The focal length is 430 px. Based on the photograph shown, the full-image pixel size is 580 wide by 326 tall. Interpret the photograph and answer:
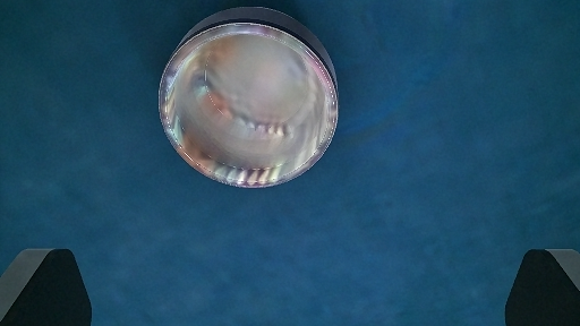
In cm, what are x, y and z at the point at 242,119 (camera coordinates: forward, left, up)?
(18.2, 2.0, 1.8)

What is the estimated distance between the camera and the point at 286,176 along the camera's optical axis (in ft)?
0.52

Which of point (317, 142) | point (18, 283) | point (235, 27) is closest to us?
point (18, 283)

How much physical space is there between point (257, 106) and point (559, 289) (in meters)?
0.13

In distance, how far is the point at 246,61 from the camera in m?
0.17

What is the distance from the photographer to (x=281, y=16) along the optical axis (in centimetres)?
14.2

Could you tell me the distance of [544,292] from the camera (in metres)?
0.07

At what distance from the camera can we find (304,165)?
0.15 meters

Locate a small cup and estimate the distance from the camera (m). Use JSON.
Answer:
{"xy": [264, 88], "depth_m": 0.175}

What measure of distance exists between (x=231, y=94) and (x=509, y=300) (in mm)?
126

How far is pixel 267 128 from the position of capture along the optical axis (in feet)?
0.60

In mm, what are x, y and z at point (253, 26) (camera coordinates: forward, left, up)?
(130, 11, 41)

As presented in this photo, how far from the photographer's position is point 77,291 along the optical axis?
0.08m

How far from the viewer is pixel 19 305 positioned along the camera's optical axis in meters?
0.07

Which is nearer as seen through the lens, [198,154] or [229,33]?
[229,33]

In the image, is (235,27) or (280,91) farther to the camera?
(280,91)
